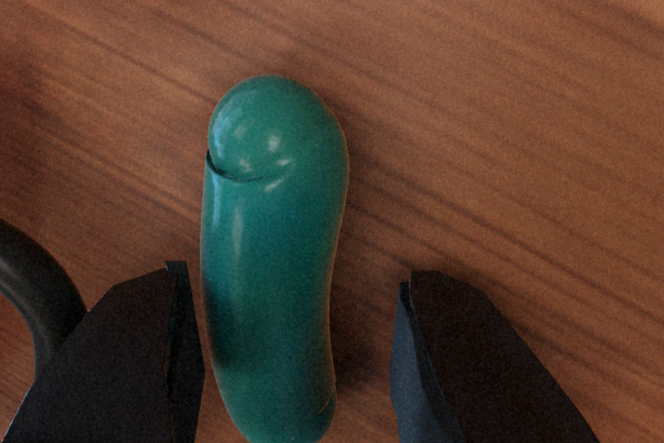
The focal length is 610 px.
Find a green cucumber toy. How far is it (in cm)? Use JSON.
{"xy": [290, 393], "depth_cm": 10.1}
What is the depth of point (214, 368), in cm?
10.4
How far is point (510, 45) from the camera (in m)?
0.080
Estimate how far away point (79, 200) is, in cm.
12.8
